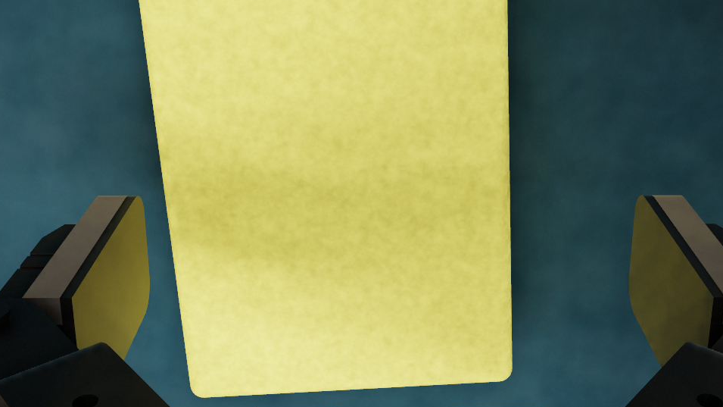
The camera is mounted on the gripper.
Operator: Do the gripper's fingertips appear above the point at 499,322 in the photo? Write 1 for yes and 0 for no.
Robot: 1.
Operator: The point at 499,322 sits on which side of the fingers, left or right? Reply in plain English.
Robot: To line up with the point at 499,322, the gripper must shift right.
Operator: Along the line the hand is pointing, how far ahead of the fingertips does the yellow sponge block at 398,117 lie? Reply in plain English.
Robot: Looking down the gripper's axis, the fingertips are behind the yellow sponge block at 398,117 by 2 cm.
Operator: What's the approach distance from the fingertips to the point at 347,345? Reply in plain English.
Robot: The axial distance from the jaws to the point at 347,345 is 2 cm.
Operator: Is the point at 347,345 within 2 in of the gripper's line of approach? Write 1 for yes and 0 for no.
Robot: 1
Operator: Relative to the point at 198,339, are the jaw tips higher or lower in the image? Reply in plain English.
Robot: The jaw tips are higher in the image.
